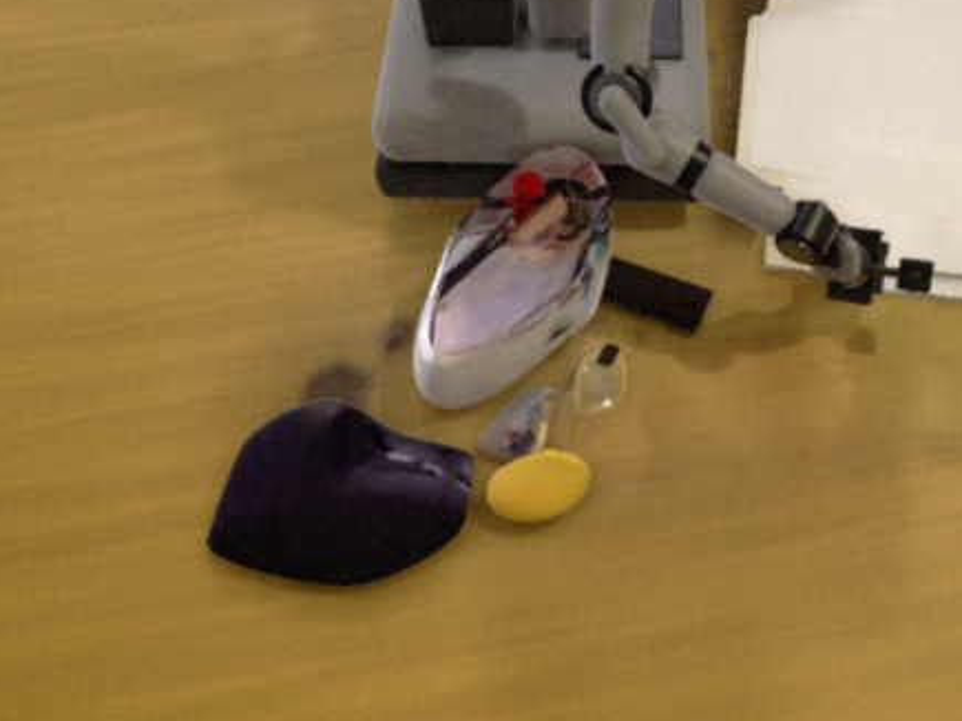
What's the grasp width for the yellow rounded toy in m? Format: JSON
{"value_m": 0.09}
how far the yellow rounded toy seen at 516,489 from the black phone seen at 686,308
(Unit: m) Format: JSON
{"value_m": 0.38}
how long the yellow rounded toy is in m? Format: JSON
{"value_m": 0.13}
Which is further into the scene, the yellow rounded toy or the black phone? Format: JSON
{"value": "black phone"}
